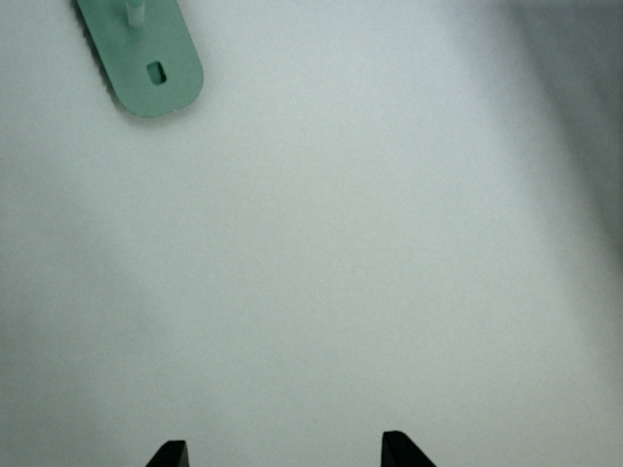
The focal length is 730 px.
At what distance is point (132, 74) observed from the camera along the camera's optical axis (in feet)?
0.61

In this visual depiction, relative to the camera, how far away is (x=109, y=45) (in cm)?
18.3

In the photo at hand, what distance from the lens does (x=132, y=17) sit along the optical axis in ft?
0.54

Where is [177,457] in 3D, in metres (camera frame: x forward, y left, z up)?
(0.096, 0.018, -0.029)

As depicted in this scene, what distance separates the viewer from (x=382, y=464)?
0.11 metres

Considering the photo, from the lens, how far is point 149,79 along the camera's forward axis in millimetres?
186

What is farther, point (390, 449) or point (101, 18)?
point (101, 18)

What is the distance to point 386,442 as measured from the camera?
0.10m

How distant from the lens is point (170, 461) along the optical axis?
9.5 centimetres

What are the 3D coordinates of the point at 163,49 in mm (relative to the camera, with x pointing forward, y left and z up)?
(186, 38, 47)

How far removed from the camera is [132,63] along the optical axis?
0.605ft

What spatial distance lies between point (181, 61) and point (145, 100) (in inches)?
0.53

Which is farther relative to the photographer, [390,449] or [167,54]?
[167,54]
